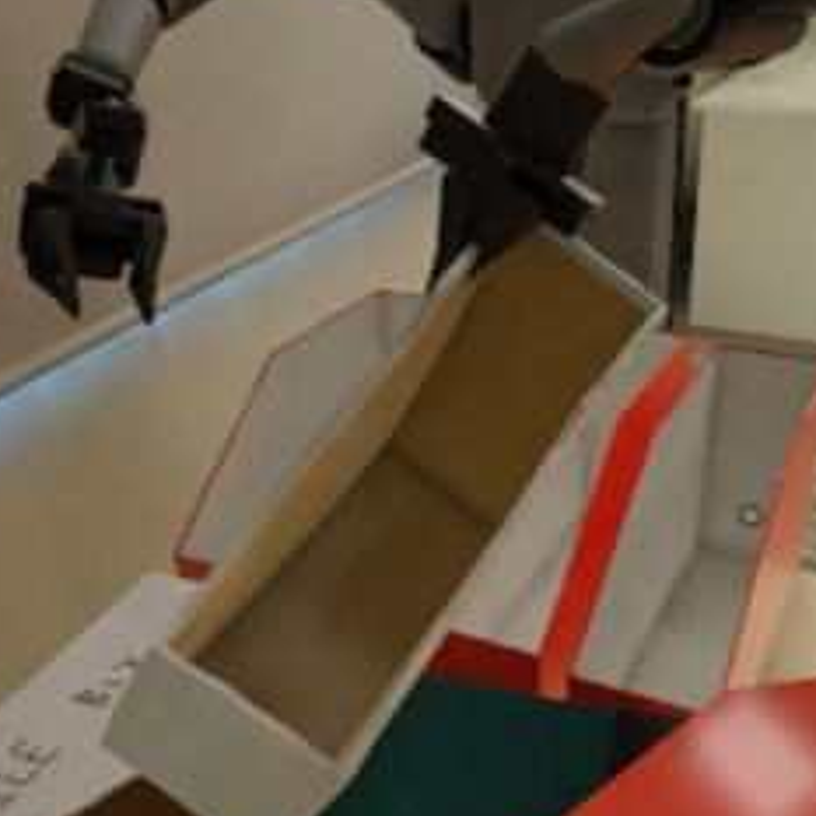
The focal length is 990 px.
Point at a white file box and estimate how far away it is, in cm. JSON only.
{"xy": [411, 523], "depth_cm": 71.7}
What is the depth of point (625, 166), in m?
0.97
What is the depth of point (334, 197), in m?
1.84
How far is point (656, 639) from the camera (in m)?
0.98
